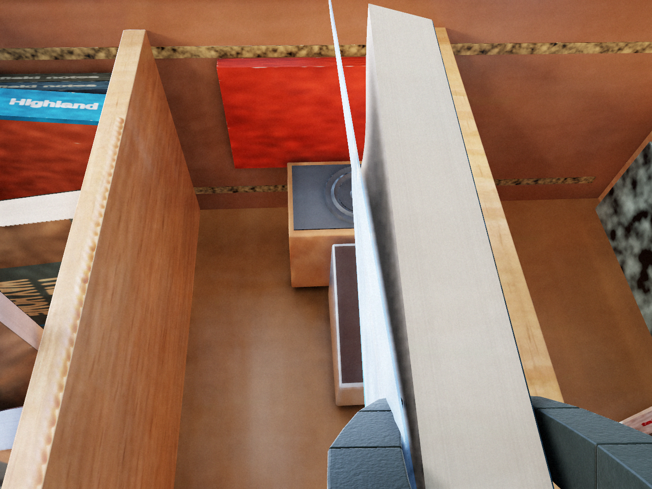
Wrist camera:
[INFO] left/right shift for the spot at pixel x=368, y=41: 1.9 centimetres to the left
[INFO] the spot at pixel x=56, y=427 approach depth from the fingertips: 13.7 centimetres
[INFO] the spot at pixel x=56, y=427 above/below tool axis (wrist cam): 6.4 centimetres down
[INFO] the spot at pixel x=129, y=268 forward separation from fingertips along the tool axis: 27.7 centimetres
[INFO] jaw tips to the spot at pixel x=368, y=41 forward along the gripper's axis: 9.0 centimetres
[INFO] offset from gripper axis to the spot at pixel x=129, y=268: 21.3 centimetres to the left, 1.6 centimetres up
